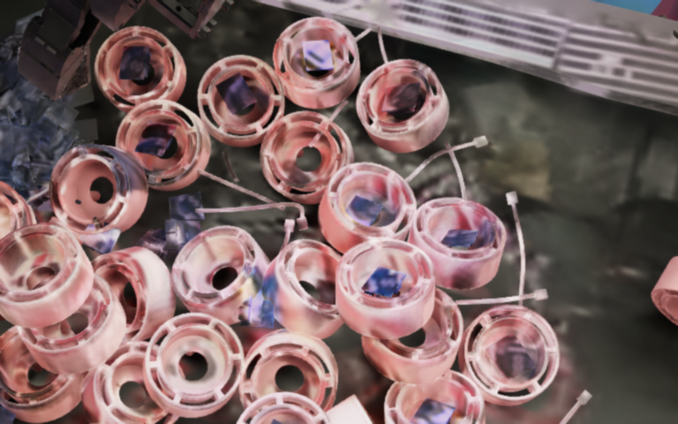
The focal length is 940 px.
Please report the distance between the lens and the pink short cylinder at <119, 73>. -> approx. 615 mm
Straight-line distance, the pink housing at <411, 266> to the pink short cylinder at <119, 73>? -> approx. 236 mm
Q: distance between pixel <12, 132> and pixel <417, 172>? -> approx. 264 mm
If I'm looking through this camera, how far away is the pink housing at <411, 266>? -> approx. 533 mm
